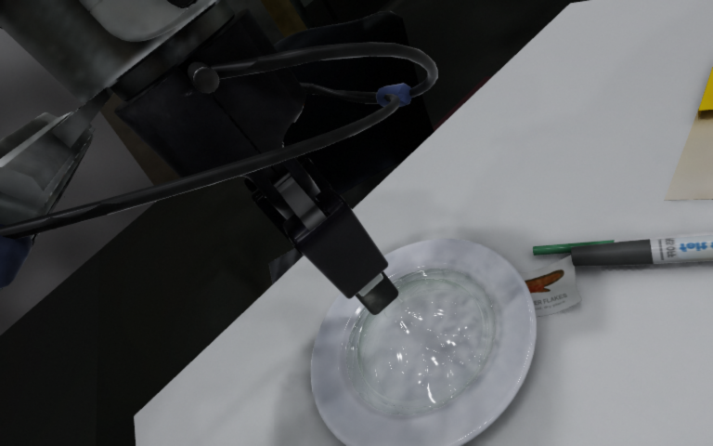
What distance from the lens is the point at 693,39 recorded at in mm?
398

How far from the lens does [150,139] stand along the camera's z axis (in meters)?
0.18

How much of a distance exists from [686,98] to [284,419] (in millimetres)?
431

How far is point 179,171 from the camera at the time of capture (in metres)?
0.19

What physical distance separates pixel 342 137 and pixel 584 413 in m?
0.21

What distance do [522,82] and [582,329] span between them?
342mm

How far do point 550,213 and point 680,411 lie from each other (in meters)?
0.17

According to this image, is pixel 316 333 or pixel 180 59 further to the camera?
pixel 316 333

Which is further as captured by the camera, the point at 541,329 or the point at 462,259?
the point at 462,259

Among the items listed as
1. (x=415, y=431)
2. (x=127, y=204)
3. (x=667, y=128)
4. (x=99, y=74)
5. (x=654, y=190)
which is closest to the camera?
(x=127, y=204)

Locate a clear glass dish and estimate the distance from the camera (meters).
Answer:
(388, 370), 0.289 meters

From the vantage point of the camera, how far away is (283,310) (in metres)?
0.45

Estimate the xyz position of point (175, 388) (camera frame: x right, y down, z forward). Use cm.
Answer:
(-19.5, 17.9, 45.1)

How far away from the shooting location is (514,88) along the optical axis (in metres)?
0.51

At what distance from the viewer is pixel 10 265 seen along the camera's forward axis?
11.5cm

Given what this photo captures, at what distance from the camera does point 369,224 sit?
0.47 m

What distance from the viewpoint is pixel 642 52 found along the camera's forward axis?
1.395ft

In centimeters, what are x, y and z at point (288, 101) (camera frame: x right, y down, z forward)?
(-3.0, -5.4, 18.5)
